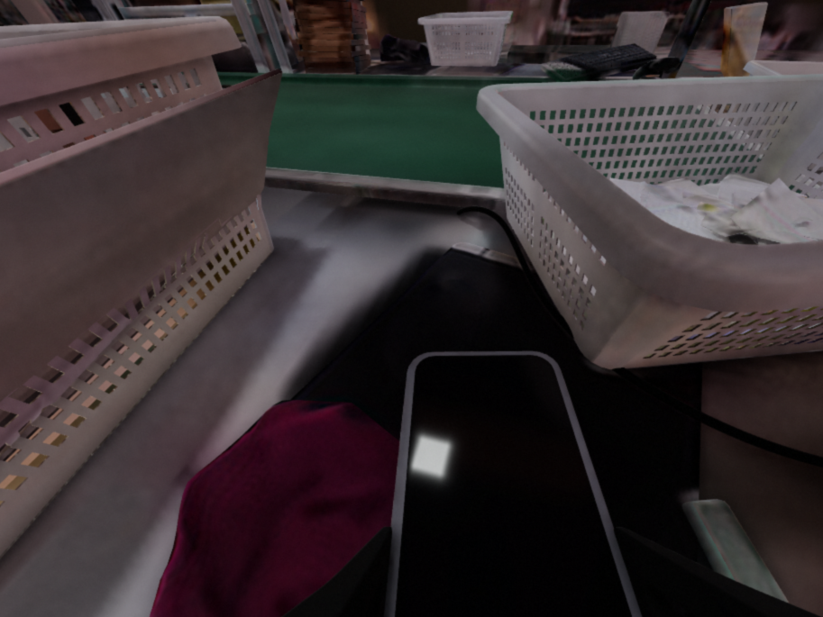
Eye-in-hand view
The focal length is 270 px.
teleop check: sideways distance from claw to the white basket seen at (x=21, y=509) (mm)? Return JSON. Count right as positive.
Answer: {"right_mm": -230}
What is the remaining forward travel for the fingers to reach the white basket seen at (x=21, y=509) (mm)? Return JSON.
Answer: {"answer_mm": 38}
